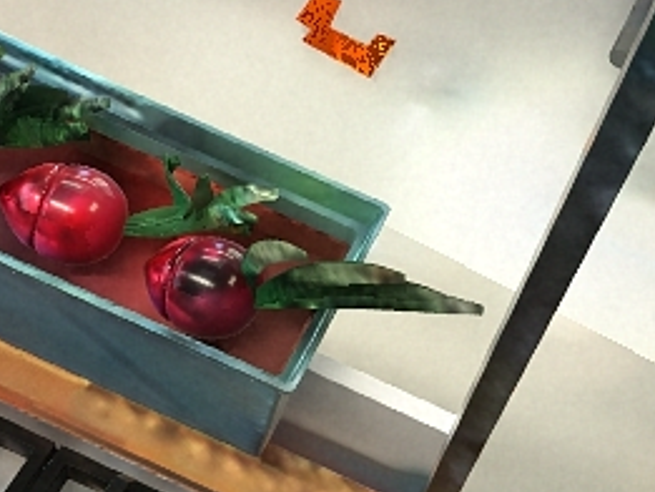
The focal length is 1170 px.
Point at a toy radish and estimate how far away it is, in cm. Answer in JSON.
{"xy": [43, 199], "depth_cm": 49.1}
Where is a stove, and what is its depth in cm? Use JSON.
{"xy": [41, 475], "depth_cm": 56.6}
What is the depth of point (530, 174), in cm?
151.8
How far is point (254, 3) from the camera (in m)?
1.591
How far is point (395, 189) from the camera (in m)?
1.458
